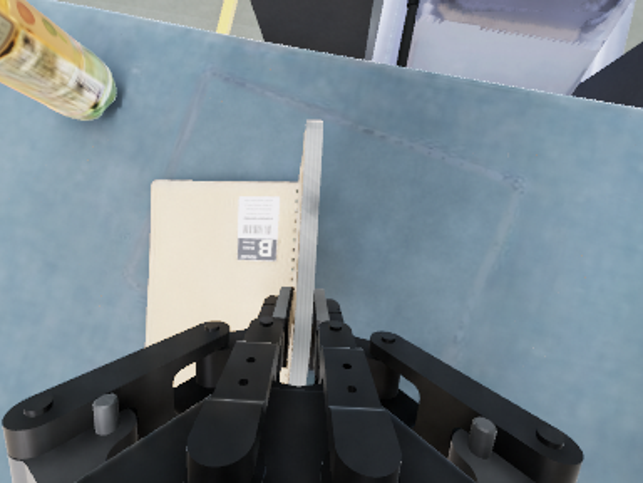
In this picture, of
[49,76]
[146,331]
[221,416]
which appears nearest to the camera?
[221,416]

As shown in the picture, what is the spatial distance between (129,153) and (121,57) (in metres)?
0.097

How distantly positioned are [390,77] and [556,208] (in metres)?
0.186

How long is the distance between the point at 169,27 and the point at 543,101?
1.164 ft

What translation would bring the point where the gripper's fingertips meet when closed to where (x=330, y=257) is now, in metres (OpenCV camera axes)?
(0.018, -0.020, 0.136)

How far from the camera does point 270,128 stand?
293 mm

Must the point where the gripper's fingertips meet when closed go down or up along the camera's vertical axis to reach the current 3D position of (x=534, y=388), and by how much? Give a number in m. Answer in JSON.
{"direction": "down", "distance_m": 0.092}

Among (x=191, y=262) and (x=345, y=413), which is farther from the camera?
(x=191, y=262)

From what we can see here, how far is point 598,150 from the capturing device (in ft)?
0.920

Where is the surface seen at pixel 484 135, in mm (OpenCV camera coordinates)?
(144, -95, 285)

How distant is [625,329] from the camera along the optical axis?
0.277m

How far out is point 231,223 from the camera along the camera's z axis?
0.280 m

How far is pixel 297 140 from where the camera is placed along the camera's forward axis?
0.956 feet

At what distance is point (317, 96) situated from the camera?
0.291 meters

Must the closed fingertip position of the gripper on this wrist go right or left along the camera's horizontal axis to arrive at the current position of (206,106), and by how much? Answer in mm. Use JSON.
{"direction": "left", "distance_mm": 101}

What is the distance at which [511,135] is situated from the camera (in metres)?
0.284

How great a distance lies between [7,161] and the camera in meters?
0.303

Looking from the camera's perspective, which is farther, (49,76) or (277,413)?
(49,76)

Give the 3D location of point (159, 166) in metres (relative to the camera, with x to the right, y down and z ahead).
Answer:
(-0.158, -0.073, 0.296)

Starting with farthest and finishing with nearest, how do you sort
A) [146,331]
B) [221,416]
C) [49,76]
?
[146,331] → [49,76] → [221,416]

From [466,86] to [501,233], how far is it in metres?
0.135

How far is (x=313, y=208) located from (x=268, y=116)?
20.3 cm

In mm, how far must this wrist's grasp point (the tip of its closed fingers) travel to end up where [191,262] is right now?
175

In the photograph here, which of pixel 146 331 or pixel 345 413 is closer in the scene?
pixel 345 413

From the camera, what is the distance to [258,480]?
56mm

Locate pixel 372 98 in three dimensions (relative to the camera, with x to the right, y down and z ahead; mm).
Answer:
(46, -132, 289)

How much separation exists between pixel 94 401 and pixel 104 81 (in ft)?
1.011
